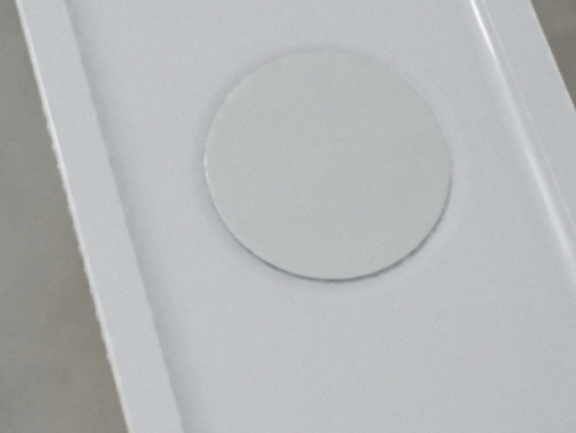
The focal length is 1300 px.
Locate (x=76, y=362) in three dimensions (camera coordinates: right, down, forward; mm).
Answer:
(-67, 46, 408)

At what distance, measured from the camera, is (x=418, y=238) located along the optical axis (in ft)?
0.853

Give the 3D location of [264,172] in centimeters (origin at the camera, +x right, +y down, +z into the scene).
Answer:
(-0.5, -0.9, 26.2)

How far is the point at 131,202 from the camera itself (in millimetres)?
257

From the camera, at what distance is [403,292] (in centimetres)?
25.7

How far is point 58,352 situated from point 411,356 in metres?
0.183

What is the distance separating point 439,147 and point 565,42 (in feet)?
0.690

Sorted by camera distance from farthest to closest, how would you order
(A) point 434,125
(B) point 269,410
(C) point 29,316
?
(C) point 29,316 > (A) point 434,125 > (B) point 269,410

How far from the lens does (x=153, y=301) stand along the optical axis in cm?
25.0

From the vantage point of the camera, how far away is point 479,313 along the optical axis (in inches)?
10.11

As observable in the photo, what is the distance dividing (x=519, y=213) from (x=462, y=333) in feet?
0.092

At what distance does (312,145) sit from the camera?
265 mm

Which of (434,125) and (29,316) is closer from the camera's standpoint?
(434,125)

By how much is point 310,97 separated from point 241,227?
32 mm

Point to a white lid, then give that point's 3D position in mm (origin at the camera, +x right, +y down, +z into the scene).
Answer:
[392, 109], at (21, -22, 269)

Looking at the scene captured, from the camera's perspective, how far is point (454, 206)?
26.4 centimetres

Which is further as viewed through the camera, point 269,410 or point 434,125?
point 434,125

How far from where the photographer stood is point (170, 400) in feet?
0.799
